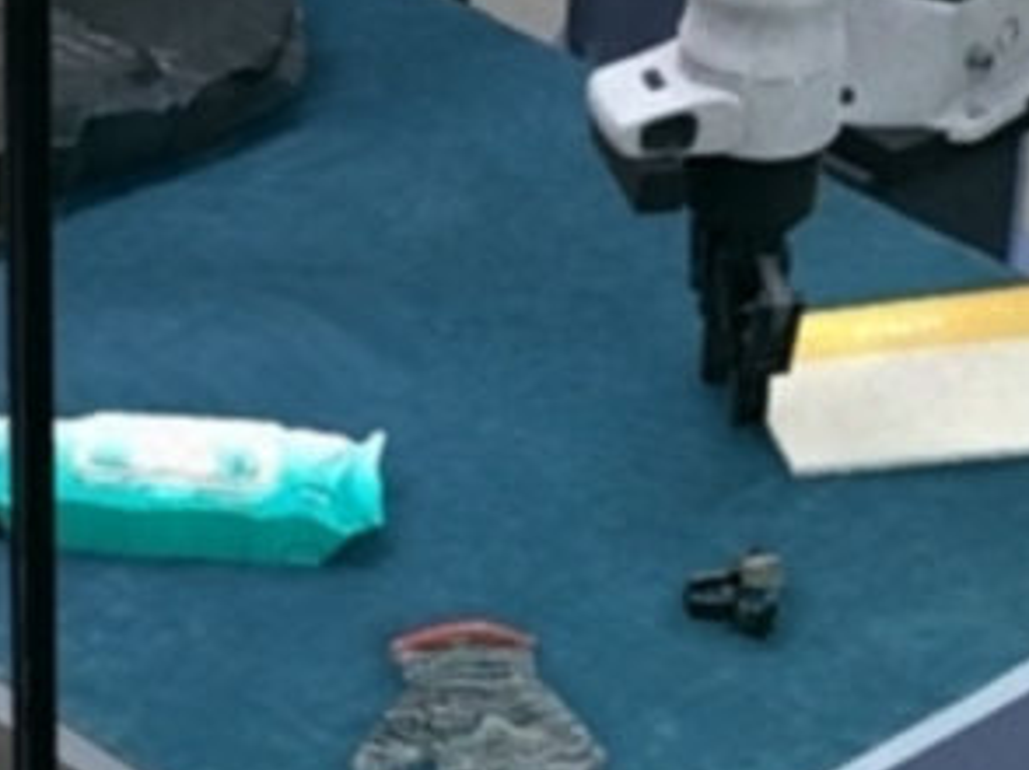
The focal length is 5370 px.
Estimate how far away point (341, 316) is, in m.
3.015
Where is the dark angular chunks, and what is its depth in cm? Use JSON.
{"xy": [743, 596], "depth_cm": 274.3}
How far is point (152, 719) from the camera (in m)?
2.645
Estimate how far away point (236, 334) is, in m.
2.991
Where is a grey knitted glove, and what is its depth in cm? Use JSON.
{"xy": [505, 722], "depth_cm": 263.4}
